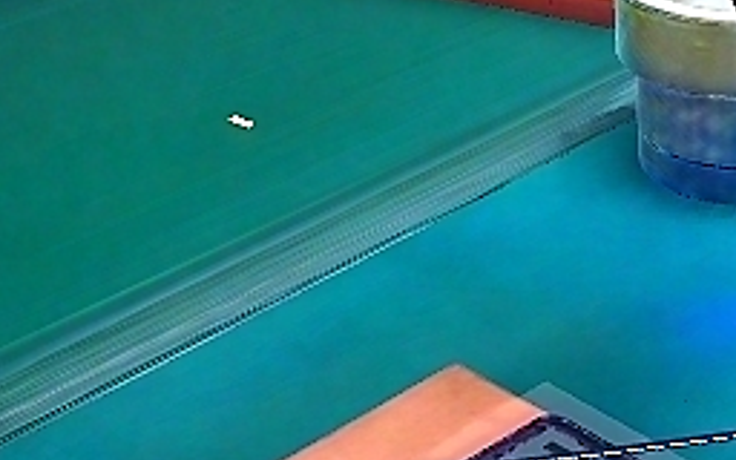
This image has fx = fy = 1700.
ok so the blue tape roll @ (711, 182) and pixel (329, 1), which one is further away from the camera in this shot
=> Pixel (329, 1) sits farther back.
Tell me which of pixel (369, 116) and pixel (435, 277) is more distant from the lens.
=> Pixel (369, 116) is further away.
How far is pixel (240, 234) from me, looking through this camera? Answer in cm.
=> I'd estimate 75.7cm.
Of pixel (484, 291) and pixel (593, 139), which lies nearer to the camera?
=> Going with pixel (484, 291).
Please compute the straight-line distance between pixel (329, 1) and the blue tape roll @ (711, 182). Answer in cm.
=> ~33.7cm
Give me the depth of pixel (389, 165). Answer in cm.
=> Around 80.4cm.
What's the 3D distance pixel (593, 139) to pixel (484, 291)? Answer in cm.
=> Roughly 14.5cm.
